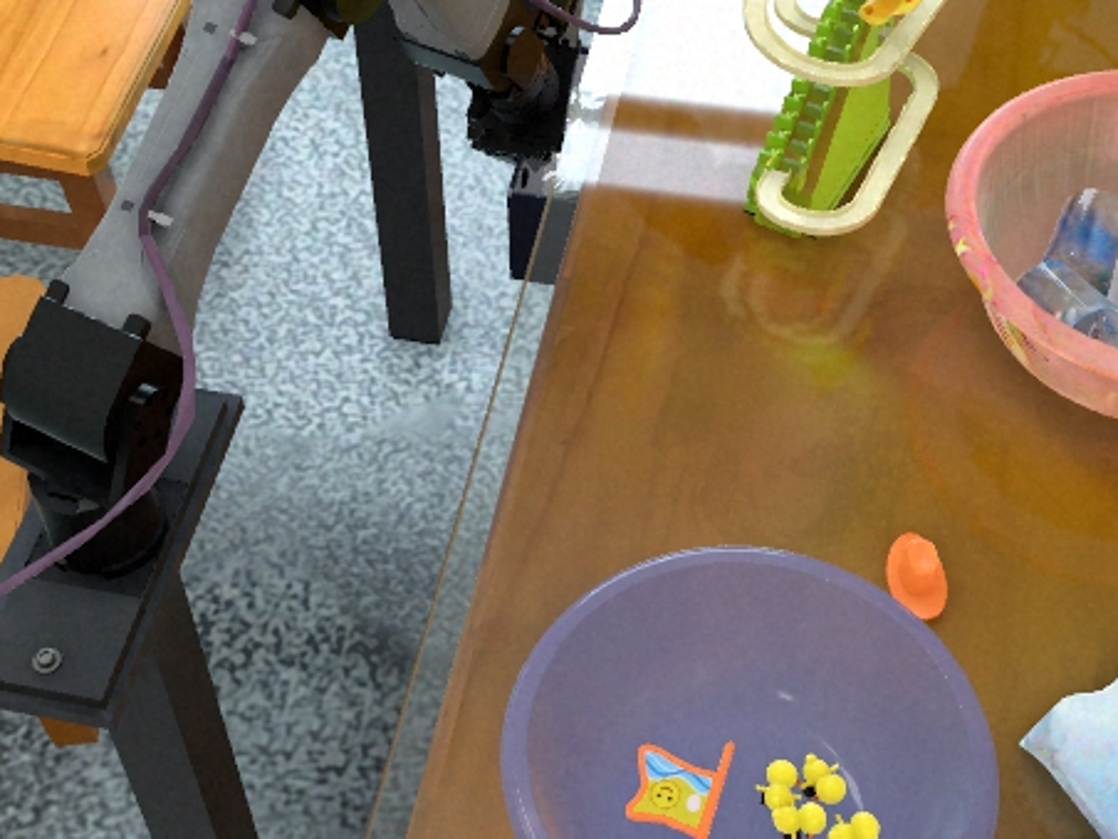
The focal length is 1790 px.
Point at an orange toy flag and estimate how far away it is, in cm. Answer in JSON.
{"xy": [669, 783], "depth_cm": 91.6}
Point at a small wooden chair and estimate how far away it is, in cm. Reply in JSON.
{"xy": [55, 28], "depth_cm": 167.7}
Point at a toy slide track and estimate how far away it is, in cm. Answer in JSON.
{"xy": [849, 102], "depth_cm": 114.3}
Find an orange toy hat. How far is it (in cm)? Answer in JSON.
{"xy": [926, 590], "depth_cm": 98.1}
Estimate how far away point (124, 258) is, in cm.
93.0
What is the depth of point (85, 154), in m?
1.56
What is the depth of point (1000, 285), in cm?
100.6
